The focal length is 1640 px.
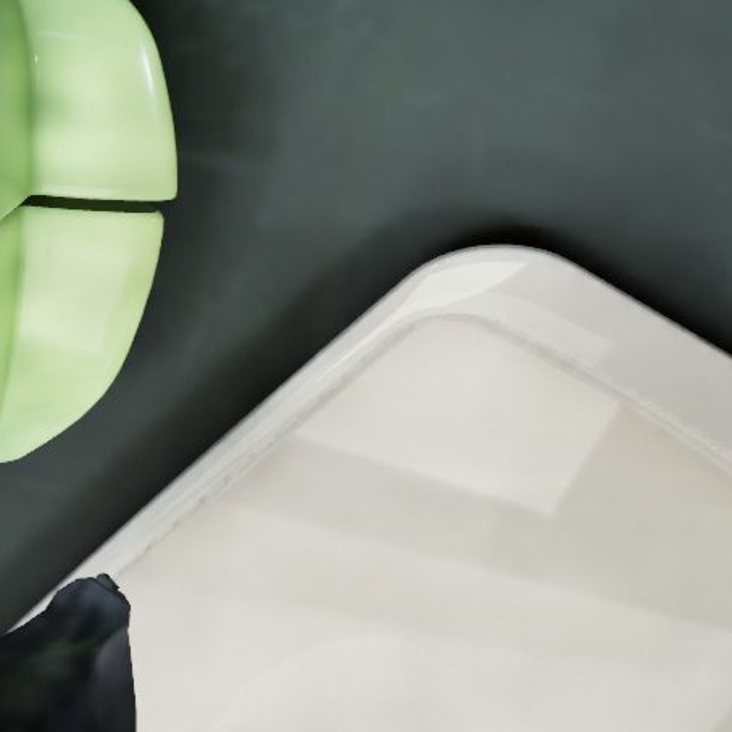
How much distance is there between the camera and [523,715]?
31.1cm

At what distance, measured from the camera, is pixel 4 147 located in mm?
195

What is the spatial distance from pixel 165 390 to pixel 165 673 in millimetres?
65

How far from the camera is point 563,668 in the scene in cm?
30.2

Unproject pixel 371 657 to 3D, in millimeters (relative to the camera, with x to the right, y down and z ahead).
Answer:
(1, 53, 302)

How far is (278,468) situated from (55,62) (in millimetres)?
95

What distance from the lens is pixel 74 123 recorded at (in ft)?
0.66

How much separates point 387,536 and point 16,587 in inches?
2.65

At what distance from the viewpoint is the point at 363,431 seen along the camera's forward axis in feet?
0.88

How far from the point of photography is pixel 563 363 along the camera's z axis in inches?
10.11

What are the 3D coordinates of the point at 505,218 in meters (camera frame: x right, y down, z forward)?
(0.021, -0.022, 0.244)

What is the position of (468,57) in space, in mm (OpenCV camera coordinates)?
(14, -43, 227)

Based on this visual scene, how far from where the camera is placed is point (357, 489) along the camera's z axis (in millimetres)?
276

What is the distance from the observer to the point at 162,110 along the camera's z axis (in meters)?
0.20

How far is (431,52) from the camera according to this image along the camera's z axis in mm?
227
